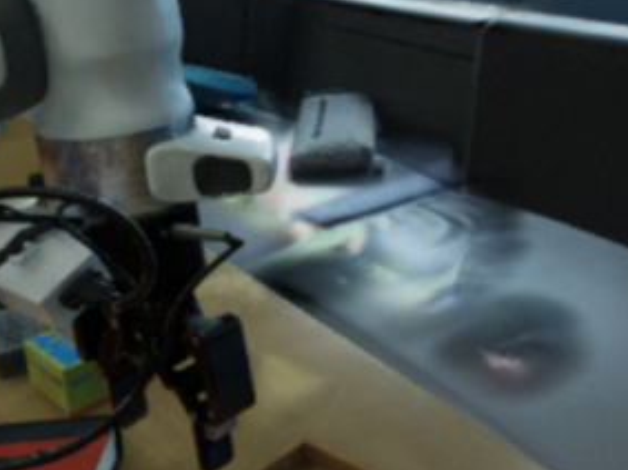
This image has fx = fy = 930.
Prompt: How far away from the viewer does point <522, 49> sit? Use centimeters.
Response: 209

Prompt: How big is the depth gap between point <398, 98> and point <265, 404>? Use centimeters.
Response: 160

Prompt: Now find how far point <203, 335> is from point <300, 176>. Use centimeters.
Response: 178

